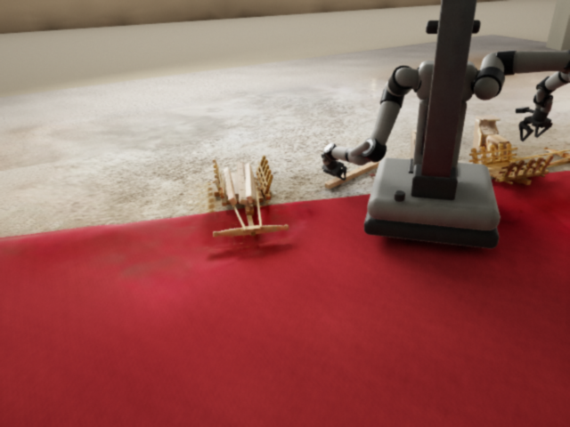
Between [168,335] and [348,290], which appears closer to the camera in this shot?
[168,335]

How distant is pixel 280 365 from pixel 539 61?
4.465ft

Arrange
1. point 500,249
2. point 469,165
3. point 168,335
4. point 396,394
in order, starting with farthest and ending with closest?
1. point 469,165
2. point 500,249
3. point 168,335
4. point 396,394

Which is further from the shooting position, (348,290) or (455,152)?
(455,152)

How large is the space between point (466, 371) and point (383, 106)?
1023 millimetres

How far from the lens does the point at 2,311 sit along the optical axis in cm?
150.6

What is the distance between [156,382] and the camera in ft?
4.002

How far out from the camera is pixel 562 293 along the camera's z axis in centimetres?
146.2

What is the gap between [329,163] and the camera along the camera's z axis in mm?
2123

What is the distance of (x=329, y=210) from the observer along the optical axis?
6.596 feet

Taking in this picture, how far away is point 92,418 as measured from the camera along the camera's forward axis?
3.705ft

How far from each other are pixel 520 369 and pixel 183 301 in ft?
3.408

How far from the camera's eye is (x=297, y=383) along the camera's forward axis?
1194 mm

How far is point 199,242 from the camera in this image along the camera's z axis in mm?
1814

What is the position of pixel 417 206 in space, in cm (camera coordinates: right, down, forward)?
(49.1, -2.5, 164.7)

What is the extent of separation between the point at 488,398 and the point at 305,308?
580 millimetres

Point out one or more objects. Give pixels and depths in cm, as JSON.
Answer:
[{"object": "yellow wooden toy cart", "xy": [519, 172], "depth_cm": 218.4}, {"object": "pale segmented slat", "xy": [242, 179], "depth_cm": 210.6}]

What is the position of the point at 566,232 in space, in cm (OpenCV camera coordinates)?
(112.7, 7.7, 177.2)
